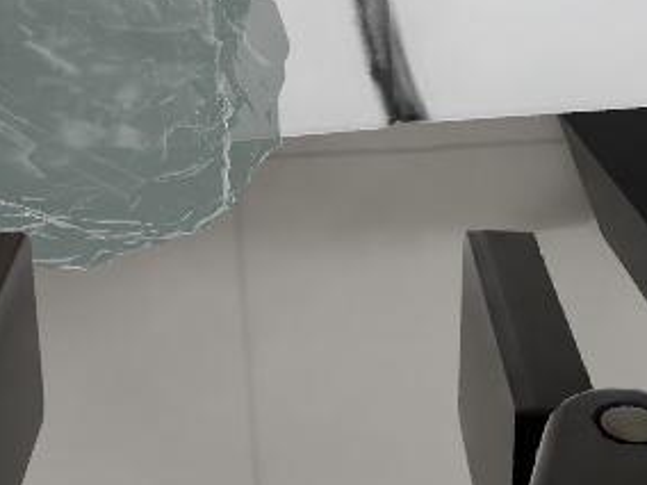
The depth at pixel (509, 479) is 4.6 inches.
The depth at pixel (627, 117) is 45.7 inches.
The depth at pixel (28, 278) is 5.8 inches.
The depth at pixel (543, 315) is 5.0 inches.
The depth at pixel (620, 399) is 4.2 inches.
A straight line from pixel (28, 278) to pixel (627, 117) would be 41.5 inches long.
A string stretched from pixel (509, 479) to pixel (620, 399) would measure 0.6 inches.
